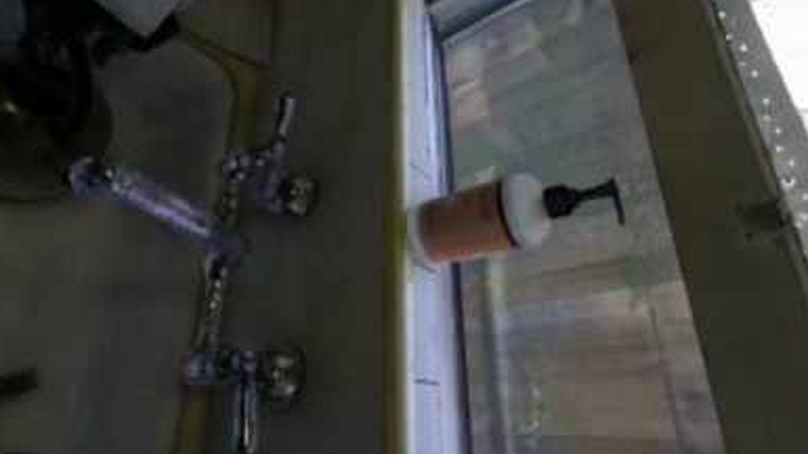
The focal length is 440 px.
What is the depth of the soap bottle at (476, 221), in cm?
39.3
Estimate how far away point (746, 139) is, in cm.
32.1
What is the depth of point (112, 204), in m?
0.656
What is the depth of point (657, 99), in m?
0.369
